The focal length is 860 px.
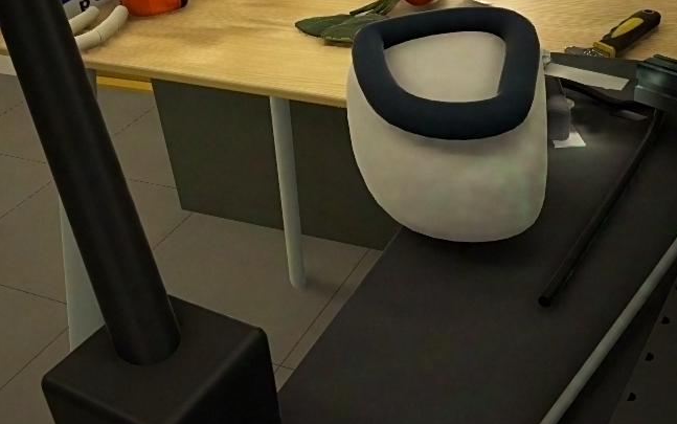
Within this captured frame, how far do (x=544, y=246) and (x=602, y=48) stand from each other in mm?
443

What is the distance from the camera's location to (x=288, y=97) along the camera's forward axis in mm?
855

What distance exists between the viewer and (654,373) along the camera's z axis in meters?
0.350

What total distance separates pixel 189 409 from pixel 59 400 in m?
0.049

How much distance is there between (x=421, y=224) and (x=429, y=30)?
0.127m

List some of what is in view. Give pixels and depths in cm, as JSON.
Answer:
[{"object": "adjustable wrench", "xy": [624, 37], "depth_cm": 84.0}, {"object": "white bent tube", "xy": [88, 40], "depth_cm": 99.0}]

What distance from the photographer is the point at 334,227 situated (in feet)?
7.981

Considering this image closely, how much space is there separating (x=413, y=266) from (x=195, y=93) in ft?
6.686

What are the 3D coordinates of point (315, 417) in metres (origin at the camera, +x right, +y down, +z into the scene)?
(-0.010, 0.087, 0.364)

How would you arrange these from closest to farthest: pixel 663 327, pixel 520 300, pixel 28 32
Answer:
pixel 28 32 → pixel 663 327 → pixel 520 300

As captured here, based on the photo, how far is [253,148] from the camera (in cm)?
241.1

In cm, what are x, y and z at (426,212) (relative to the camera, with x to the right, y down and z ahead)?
(4.3, 0.0, 42.3)

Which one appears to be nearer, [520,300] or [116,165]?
[116,165]

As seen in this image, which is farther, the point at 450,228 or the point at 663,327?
the point at 450,228

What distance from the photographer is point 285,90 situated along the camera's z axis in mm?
852

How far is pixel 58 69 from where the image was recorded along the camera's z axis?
0.988 feet

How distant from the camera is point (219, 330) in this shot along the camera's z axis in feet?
1.007

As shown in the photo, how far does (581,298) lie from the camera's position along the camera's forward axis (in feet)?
1.353
